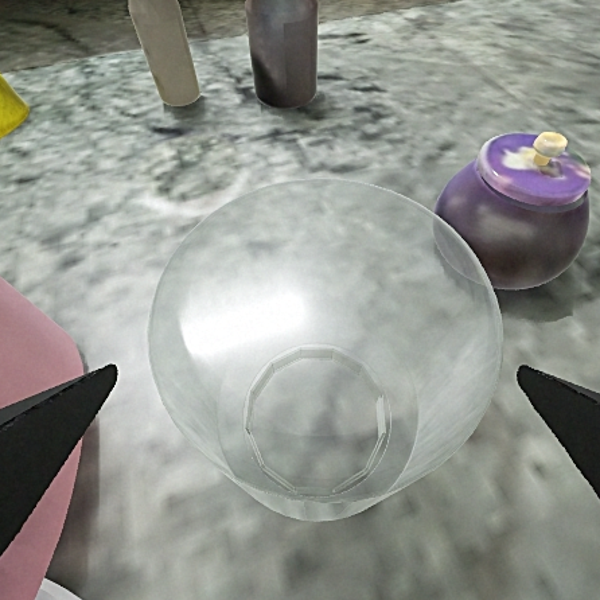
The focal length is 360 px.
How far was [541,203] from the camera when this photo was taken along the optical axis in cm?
19.1

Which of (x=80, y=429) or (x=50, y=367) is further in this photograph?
(x=50, y=367)

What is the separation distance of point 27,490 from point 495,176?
0.228 m

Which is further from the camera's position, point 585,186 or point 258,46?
point 258,46

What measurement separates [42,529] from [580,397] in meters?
0.184

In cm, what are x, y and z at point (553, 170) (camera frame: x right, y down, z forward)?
(14.4, -7.5, 19.5)

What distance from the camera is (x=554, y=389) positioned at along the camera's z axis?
76mm

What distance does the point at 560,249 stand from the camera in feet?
0.659

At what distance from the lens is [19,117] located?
354 millimetres

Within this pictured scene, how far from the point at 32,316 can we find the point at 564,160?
29.9cm

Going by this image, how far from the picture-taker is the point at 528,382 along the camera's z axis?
0.085m

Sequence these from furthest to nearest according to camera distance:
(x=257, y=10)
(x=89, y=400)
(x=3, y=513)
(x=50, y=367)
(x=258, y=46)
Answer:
(x=258, y=46) > (x=257, y=10) > (x=50, y=367) > (x=89, y=400) > (x=3, y=513)

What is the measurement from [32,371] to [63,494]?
0.173ft

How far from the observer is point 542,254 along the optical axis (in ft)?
0.662

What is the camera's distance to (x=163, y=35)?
0.307 meters

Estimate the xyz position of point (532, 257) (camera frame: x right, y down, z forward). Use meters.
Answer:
(0.134, -0.027, 0.203)

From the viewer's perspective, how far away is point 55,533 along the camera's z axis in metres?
0.157

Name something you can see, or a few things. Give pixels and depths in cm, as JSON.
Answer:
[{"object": "clear round container", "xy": [289, 324], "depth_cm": 8.6}, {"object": "red capped bottle", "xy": [182, 82], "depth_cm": 34.6}, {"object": "dark bottle", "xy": [277, 51], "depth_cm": 31.0}]
